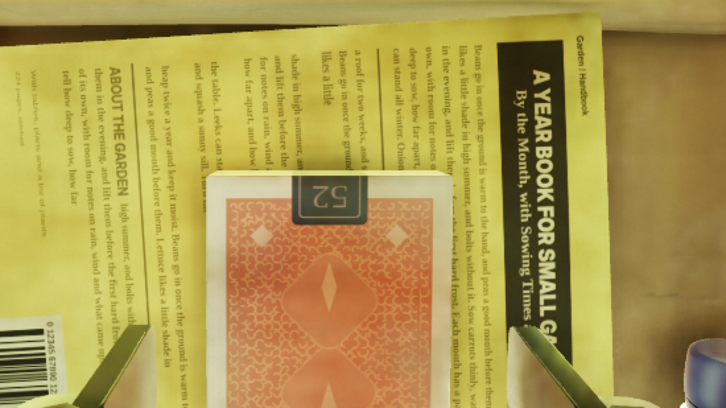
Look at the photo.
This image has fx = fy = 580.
Homework: in the wrist camera image, how far above or below the gripper axis is point x=570, y=275? I need it in centimeters. Say it as you would aloud.
Up: one centimetre.

You're trying to reach point x=570, y=275. Move left or right?
Right.

